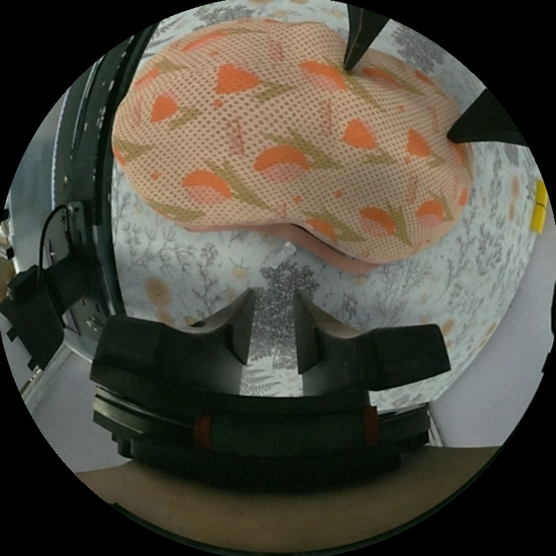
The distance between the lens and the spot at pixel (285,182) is 110 mm.
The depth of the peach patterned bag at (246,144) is 90 mm.
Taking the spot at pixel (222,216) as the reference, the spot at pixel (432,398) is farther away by 208 mm.
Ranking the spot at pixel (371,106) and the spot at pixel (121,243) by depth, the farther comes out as the spot at pixel (121,243).
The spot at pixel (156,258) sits 176 mm from the camera.
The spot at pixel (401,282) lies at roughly 182 mm from the camera.
